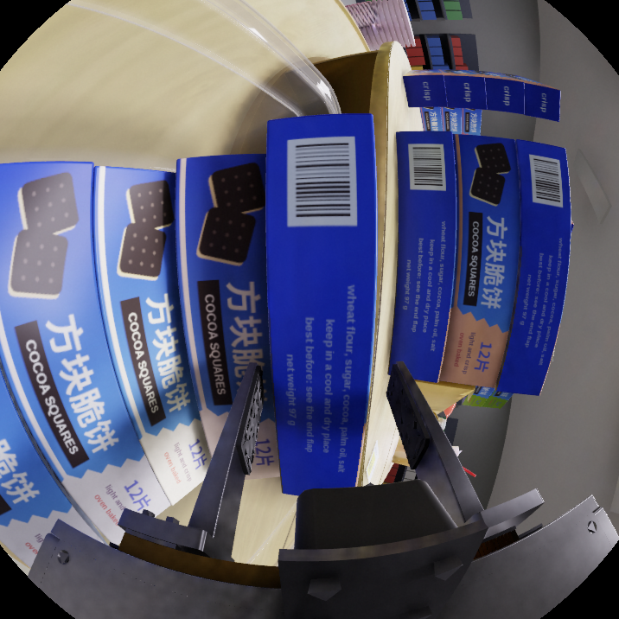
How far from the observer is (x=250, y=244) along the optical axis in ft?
0.425

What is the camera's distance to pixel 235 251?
0.423 ft

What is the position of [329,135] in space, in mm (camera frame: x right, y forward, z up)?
(9, 96, 73)

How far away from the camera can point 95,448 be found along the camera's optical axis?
91 millimetres

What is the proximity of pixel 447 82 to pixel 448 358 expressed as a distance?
0.332 m

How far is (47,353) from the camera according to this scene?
73 mm

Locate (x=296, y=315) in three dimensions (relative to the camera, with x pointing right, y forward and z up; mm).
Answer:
(-5, 115, -2)

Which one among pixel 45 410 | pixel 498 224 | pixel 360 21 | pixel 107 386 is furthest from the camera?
pixel 360 21

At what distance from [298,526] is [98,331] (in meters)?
0.119

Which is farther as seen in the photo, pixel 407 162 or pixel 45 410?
pixel 407 162

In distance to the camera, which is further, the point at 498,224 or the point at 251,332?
the point at 498,224

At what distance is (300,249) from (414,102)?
32.5 centimetres

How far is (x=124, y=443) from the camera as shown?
0.354ft

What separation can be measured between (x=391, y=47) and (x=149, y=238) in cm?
31.3

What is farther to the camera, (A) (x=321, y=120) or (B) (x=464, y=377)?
(B) (x=464, y=377)

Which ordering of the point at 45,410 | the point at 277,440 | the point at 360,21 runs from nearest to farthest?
1. the point at 45,410
2. the point at 277,440
3. the point at 360,21

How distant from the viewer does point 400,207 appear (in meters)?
0.191

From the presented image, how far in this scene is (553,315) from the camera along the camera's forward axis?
15.0 centimetres

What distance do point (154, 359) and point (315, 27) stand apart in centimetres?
58.9

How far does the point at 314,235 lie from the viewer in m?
0.107

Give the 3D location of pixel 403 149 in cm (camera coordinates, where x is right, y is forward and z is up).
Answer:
(7.5, 17.8, 12.7)

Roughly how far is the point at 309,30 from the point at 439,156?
0.404m

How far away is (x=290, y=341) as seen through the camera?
0.389ft
